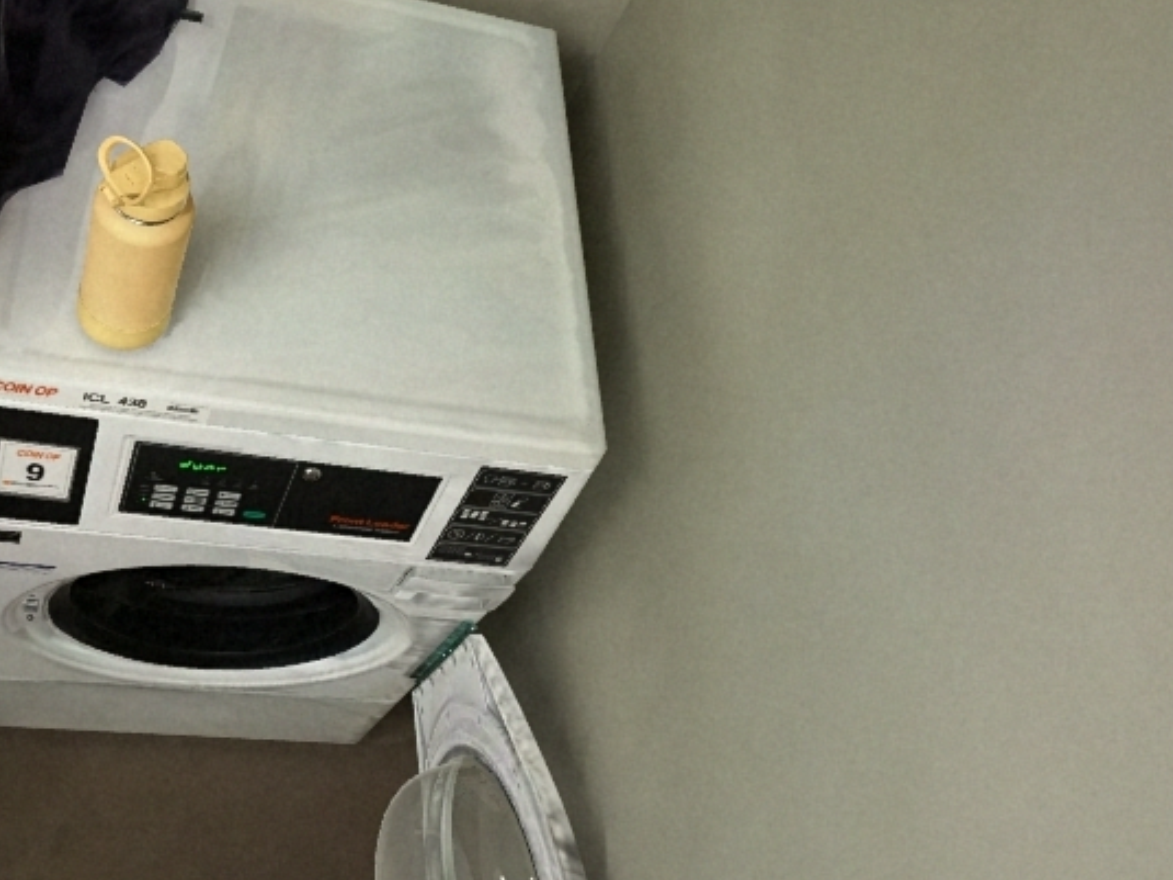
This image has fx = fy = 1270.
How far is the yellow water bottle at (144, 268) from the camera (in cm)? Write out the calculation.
True size ≈ 8.7 cm
Opposite edges: (85, 259), (179, 274)
Size in the image = √((179 - 85)² + (274 - 259)²) = 95 px
Distance = focal length · true size / size in the image = 1270 · 8.7 / 95 = 116.3 cm
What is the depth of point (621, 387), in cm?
179.0
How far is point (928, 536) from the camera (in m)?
1.131
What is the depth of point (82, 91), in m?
1.422
